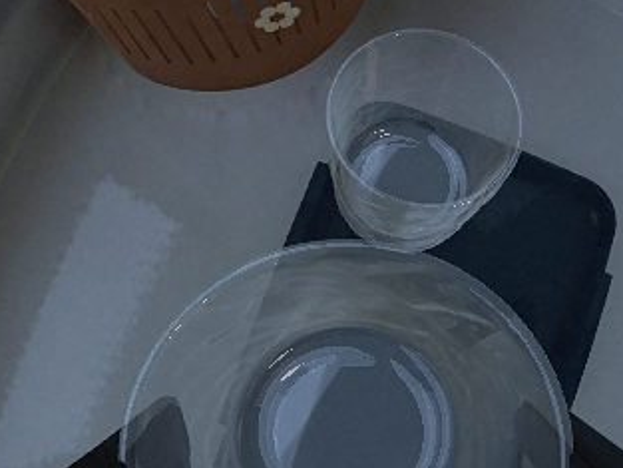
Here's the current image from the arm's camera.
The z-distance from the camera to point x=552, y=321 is 24 cm.
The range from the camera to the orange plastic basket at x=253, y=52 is 25 cm.
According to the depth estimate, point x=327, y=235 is 26 cm from the camera.
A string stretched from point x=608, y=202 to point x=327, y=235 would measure 14 cm.
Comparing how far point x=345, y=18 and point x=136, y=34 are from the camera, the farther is point x=345, y=18.
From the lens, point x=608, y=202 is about 24 cm away.
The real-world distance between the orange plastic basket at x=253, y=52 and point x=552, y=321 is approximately 20 cm.
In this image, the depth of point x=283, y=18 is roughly 23 cm.
